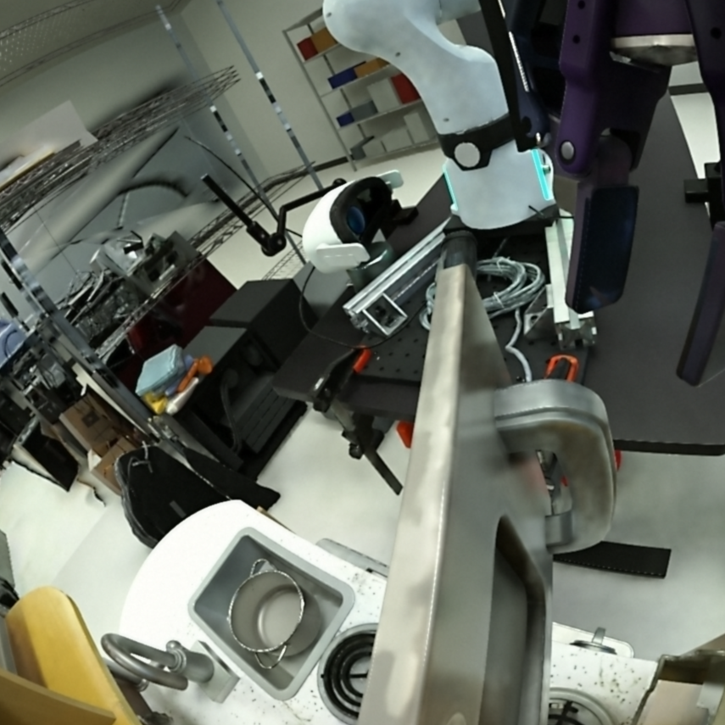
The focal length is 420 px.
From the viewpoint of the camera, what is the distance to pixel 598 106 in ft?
0.24

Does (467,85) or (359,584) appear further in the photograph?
(359,584)

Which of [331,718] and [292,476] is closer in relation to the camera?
[331,718]

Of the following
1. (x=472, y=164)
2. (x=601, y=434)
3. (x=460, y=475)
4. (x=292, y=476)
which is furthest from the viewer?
(x=292, y=476)

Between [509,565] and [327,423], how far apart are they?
1.50 meters

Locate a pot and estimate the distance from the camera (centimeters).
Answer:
[277, 604], 57.9 centimeters

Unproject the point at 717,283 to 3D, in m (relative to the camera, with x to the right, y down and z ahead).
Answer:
(0.070, -0.013, 0.062)

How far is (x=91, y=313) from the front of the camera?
4.540 ft

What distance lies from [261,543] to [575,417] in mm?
597

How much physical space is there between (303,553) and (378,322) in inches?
13.53

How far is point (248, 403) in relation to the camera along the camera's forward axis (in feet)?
5.07

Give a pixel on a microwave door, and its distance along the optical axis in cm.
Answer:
[433,688], 4.9 cm

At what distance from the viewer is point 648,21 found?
5.2 cm

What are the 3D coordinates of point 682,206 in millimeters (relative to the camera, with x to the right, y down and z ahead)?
(464, -211, 457)

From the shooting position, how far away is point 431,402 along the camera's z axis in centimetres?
8.5

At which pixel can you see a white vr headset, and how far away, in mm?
[350, 209], 672 mm

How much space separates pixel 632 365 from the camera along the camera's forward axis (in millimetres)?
352

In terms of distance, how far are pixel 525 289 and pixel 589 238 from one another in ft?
1.25

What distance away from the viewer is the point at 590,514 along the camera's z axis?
0.14m

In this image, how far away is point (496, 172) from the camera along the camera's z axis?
1.584ft
